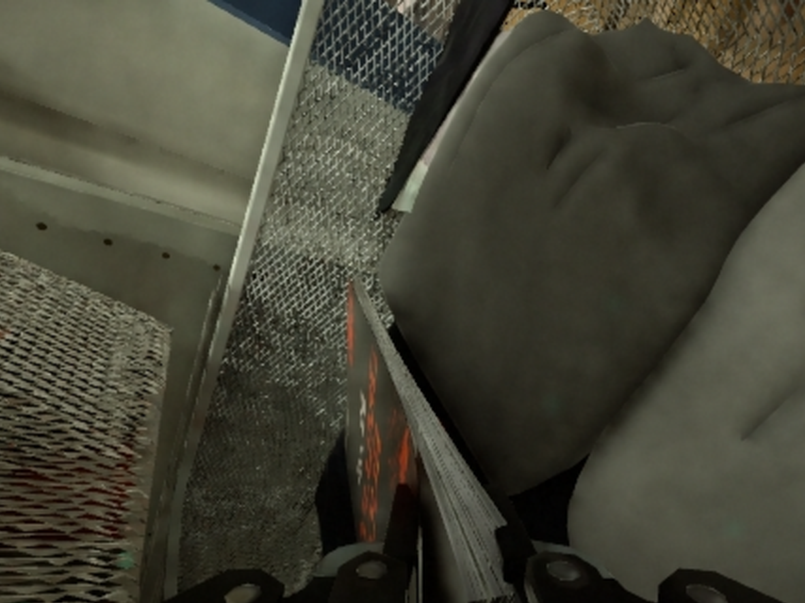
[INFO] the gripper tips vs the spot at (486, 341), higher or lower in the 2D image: lower
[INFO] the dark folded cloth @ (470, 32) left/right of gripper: right
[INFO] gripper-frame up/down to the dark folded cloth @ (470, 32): up 21.1 cm
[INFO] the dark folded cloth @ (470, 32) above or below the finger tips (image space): above
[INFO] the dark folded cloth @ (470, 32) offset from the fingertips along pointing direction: 10.6 cm
